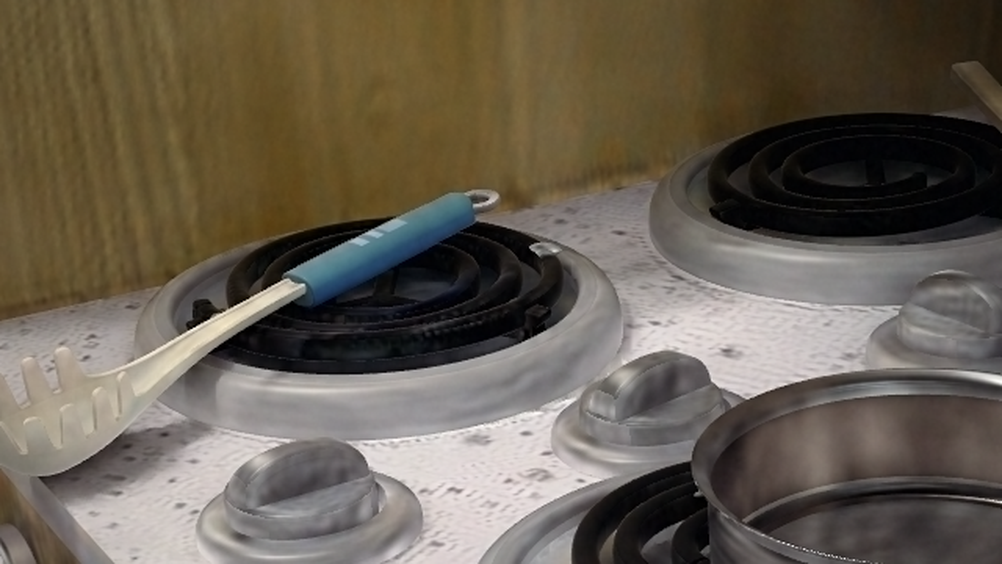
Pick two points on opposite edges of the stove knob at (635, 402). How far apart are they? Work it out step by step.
Actual span ≈ 3.6 cm
Opposite edges: (579, 414), (718, 386)
Span in pixels = √((718 − 579)² + (414 − 386)²) = 142 px
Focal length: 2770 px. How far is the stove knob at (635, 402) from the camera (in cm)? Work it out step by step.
Distance = focal length × actual span ÷ span in pixels = 2770 × 3.6 ÷ 142 = 70.2 cm
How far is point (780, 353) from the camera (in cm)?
75.0
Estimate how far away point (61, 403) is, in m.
0.716
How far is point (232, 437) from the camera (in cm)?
71.8
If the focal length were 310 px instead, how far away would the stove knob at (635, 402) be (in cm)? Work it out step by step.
Distance = focal length × actual span ÷ span in pixels = 310 × 3.6 ÷ 142 = 7.9 cm
